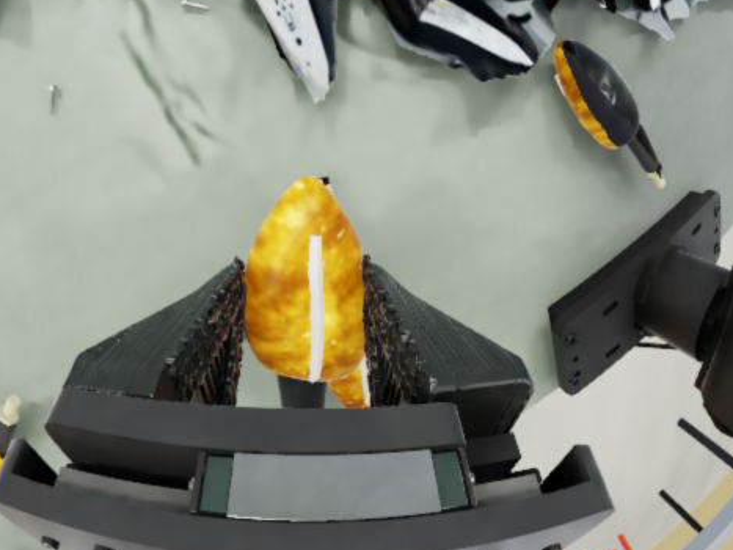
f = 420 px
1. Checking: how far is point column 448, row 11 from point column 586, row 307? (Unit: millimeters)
about 190 mm
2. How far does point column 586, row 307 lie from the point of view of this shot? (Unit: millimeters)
about 244 mm
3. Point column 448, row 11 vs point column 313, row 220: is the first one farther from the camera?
yes
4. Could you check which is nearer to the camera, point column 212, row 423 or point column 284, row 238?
point column 212, row 423
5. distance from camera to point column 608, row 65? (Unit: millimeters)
about 182 mm
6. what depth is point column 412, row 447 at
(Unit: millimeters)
about 61 mm
